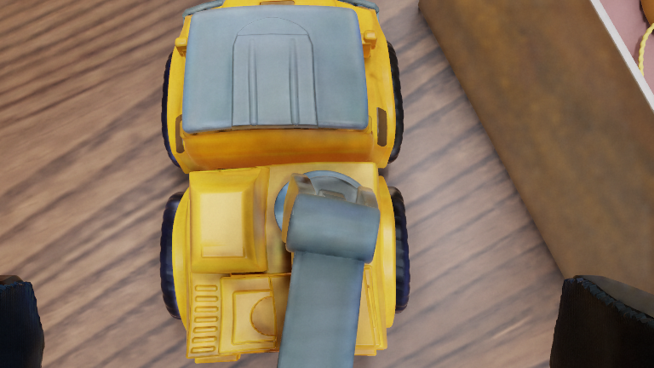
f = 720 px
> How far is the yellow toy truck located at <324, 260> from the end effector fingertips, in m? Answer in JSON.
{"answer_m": 0.048}
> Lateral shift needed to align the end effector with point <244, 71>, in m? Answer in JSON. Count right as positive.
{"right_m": -0.013}
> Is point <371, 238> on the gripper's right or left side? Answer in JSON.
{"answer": "right"}
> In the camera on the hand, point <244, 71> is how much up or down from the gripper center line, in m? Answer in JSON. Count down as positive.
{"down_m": -0.011}
